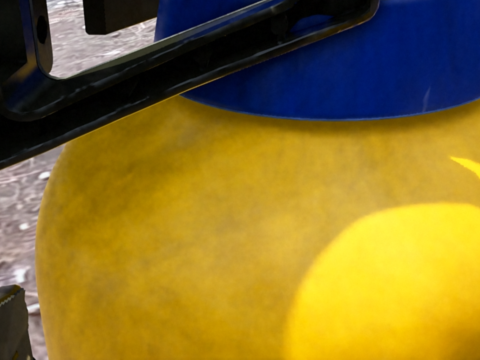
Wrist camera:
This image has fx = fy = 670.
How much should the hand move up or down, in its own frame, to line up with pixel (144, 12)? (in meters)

up 0.038 meters

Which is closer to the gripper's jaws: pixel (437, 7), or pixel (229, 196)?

pixel (229, 196)

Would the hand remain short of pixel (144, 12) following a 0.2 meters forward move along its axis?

no

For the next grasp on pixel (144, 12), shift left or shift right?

left

